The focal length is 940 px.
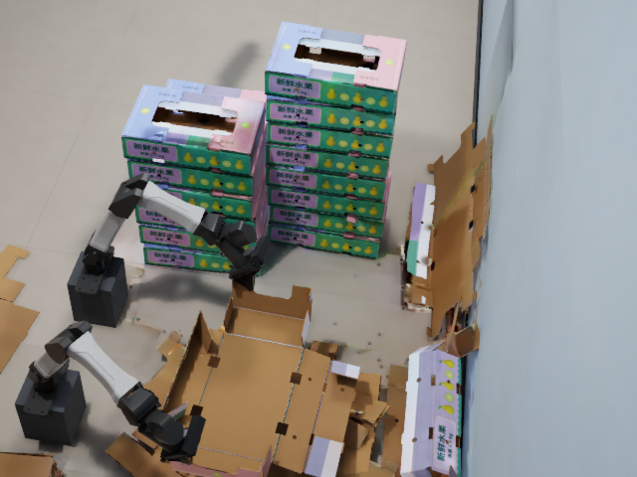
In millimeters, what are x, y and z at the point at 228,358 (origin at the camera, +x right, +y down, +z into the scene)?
(-267, 355, 2780)

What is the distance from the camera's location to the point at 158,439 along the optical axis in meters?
2.238

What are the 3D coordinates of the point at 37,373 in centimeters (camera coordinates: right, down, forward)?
(-76.0, 36.5, 253.7)

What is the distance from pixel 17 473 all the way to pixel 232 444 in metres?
0.594

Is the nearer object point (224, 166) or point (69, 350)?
point (69, 350)

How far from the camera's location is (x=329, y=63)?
296.1 cm

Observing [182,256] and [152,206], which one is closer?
[152,206]

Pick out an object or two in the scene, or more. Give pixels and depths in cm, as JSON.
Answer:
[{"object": "fruit box", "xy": [156, 138], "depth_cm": 282.2}, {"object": "unfolded cardboard box", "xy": [232, 448], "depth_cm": 257.5}, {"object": "printed cardboard", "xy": [427, 428], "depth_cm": 258.1}]

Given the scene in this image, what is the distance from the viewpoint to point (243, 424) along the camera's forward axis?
2.627m

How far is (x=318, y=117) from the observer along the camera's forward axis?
287.5 centimetres

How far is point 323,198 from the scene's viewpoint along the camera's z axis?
314.5cm

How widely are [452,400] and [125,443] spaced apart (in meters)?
0.943

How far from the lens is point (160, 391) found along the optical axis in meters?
2.843

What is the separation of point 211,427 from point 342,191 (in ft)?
3.036

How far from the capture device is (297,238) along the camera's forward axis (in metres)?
3.313

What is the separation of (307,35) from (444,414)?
1219 millimetres

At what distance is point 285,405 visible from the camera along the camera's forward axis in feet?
8.767

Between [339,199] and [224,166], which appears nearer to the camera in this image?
[224,166]
